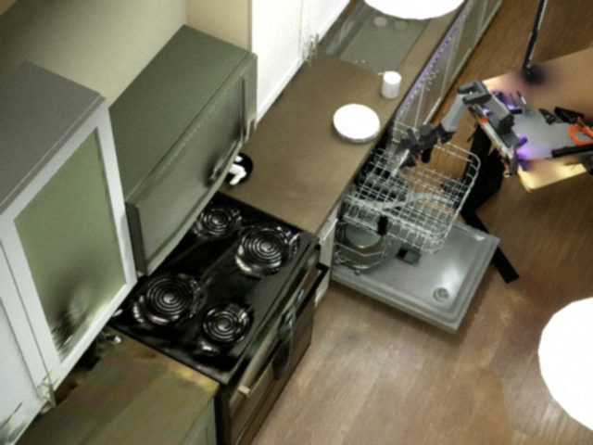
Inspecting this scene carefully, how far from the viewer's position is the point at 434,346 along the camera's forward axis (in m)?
4.753

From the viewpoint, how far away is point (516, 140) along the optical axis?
14.684ft

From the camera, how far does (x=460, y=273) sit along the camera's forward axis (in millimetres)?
4763

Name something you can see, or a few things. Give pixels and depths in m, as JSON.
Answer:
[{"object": "white plate", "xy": [367, 123], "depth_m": 4.328}, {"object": "dishwasher rack", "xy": [425, 197], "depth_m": 4.550}, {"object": "white mug", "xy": [388, 82], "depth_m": 4.386}]

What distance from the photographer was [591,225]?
522.6cm

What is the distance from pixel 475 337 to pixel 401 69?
1.358 metres

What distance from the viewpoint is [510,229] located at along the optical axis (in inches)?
204.30

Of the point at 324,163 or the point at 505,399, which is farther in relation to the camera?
the point at 505,399

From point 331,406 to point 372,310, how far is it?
56.9 cm

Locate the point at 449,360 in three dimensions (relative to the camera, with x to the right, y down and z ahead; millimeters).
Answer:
(742, 666, 4711)

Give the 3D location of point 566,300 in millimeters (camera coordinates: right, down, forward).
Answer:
(1370, 397, 4939)

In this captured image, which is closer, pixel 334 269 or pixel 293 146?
pixel 293 146

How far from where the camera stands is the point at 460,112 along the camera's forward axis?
4253mm

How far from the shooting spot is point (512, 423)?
4.530 meters

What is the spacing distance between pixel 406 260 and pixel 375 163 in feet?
1.676

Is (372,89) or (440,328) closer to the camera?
(372,89)

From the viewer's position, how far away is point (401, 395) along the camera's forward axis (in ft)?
15.059

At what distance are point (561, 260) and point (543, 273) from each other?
0.143 meters
